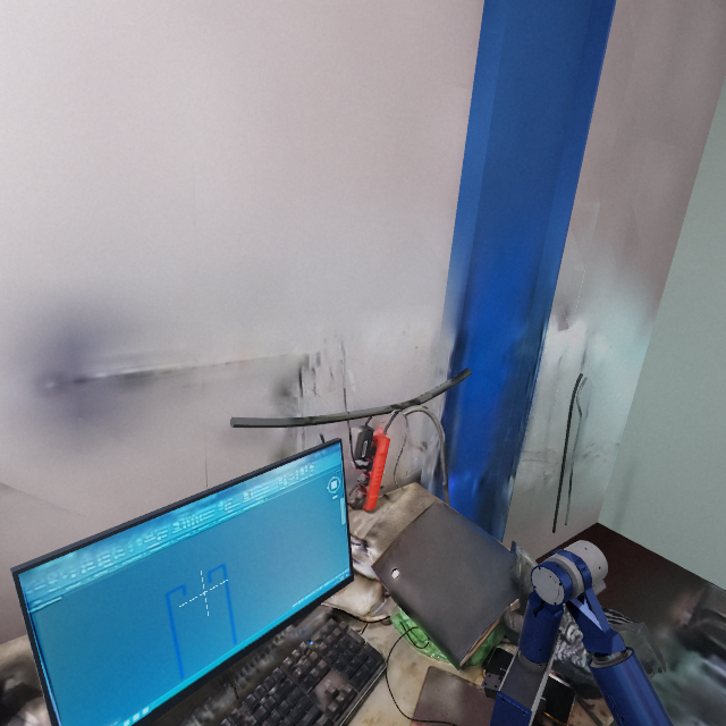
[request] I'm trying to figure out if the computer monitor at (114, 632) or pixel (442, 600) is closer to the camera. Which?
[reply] The computer monitor at (114, 632)
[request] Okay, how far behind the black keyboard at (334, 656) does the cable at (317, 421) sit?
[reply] About 25.8cm
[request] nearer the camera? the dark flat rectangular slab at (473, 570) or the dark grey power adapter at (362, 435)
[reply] The dark flat rectangular slab
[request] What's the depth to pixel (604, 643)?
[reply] About 58.5cm
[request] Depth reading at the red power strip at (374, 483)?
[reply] About 122.7cm
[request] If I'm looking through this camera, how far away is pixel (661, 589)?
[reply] About 213.0cm
